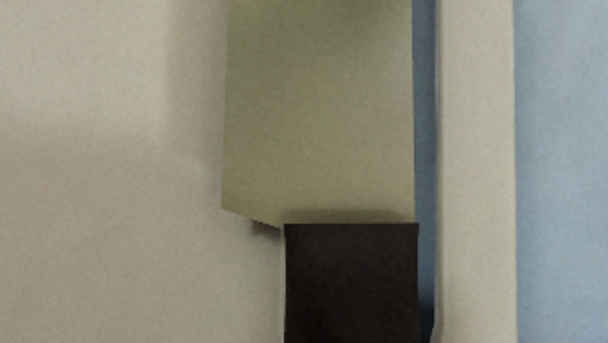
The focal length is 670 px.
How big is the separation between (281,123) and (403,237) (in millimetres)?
26

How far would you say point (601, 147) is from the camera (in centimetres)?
13.1

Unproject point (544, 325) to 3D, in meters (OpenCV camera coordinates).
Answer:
(0.047, 0.030, 0.130)

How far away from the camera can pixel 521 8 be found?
0.134 meters

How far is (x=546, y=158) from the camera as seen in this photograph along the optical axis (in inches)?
5.20

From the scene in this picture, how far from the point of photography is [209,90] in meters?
0.129

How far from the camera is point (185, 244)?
127 millimetres

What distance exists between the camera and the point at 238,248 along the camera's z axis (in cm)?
12.6

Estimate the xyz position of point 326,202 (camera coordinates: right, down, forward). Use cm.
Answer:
(0.4, 0.5, 10.5)

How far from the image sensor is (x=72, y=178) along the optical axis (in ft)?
0.425

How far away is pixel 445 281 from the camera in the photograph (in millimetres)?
124

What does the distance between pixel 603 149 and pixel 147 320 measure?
3.70 inches

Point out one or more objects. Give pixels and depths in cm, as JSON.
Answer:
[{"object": "kitchen knife", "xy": [286, 149], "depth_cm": 10.5}]
